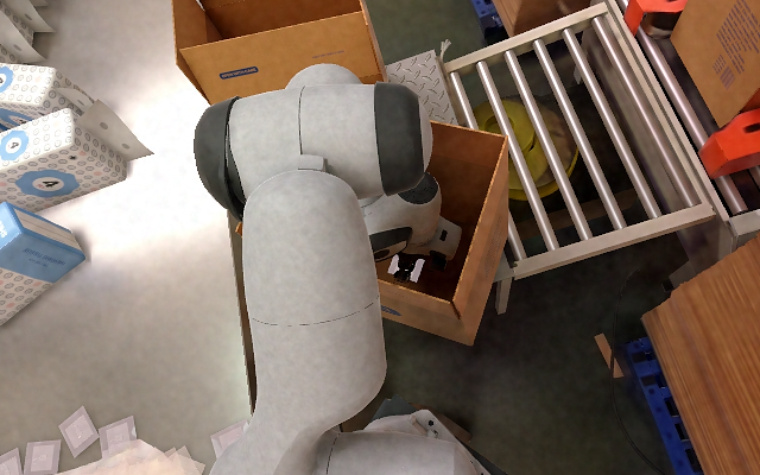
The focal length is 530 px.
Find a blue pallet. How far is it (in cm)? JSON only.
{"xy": [672, 444], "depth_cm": 131.1}
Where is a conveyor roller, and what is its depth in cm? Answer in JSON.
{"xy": [455, 83], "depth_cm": 136.5}
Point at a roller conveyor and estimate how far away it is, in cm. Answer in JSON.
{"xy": [548, 261], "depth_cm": 117.0}
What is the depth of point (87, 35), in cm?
121.6
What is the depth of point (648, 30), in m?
1.251
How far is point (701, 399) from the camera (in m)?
1.170
